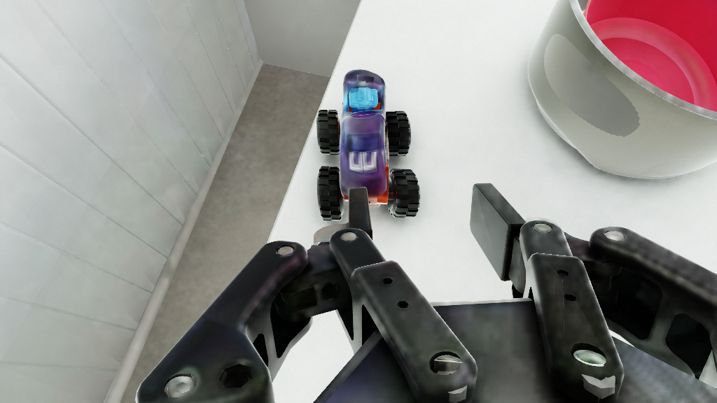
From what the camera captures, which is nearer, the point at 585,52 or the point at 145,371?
the point at 585,52

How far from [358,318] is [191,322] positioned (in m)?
0.954

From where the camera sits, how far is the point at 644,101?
7.82 inches

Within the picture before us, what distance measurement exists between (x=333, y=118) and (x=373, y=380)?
188 mm

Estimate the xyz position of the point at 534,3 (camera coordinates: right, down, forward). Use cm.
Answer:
(13.4, -15.1, 32.2)

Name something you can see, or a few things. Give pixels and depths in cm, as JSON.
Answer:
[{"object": "toy monster truck", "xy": [360, 149], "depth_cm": 21.7}, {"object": "saucepan", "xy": [594, 92], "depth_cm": 21.6}]

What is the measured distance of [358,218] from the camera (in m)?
0.141

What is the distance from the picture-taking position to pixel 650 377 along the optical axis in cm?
7.9

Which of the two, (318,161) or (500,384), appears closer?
(500,384)

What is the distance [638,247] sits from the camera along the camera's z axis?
115 mm

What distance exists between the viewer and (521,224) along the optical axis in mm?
134

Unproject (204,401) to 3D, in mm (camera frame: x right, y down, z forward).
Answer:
(-27, 35, 73)

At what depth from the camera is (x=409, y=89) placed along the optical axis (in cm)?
28.9

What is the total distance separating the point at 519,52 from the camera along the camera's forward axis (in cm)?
30.2

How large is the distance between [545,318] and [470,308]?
0.67 inches

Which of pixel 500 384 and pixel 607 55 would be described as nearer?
pixel 500 384

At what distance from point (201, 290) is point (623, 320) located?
977 mm

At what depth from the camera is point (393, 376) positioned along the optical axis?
0.264 feet
